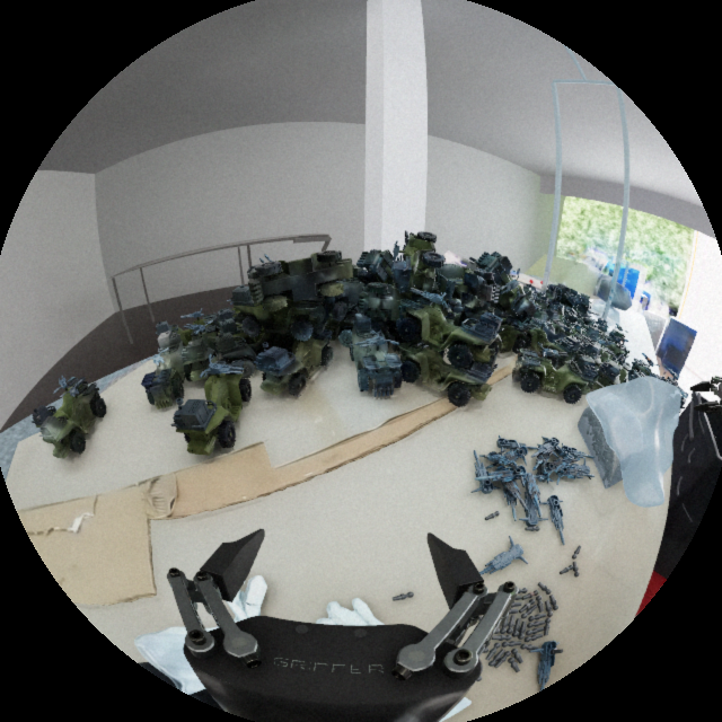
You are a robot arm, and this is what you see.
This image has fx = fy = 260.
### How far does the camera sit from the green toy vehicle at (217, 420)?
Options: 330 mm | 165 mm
330 mm

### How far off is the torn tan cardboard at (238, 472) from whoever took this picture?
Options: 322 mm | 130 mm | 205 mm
322 mm

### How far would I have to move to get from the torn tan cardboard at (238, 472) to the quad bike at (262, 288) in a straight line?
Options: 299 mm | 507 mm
299 mm

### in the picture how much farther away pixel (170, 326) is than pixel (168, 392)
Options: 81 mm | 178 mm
178 mm

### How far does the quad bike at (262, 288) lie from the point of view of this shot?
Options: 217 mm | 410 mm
410 mm

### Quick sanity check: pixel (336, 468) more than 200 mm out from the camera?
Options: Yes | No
Yes

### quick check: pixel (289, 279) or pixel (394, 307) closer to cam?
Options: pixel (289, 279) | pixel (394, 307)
pixel (289, 279)

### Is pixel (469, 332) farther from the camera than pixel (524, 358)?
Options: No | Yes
No

